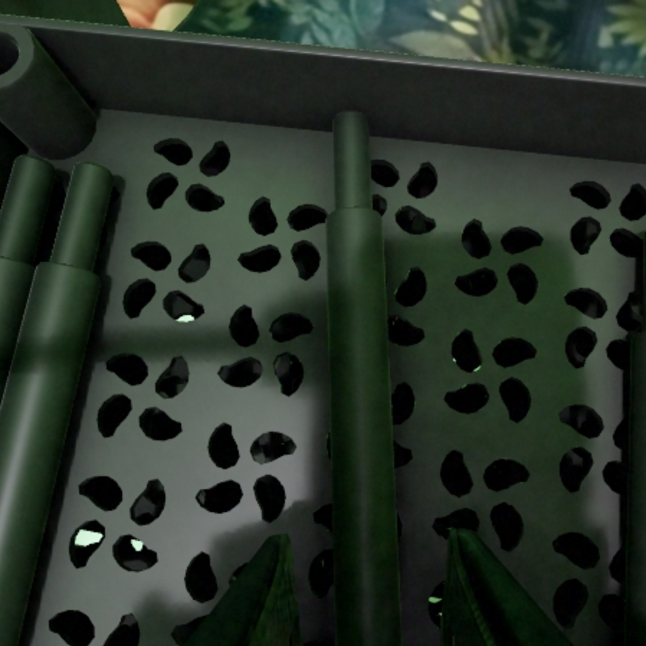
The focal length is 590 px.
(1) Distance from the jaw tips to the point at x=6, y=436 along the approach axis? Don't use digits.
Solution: Two centimetres
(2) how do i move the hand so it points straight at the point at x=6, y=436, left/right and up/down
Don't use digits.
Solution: Left by six centimetres / up by one centimetre
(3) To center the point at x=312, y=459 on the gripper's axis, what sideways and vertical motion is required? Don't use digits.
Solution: Left by one centimetre / up by zero centimetres
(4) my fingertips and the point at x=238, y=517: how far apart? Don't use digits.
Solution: Three centimetres
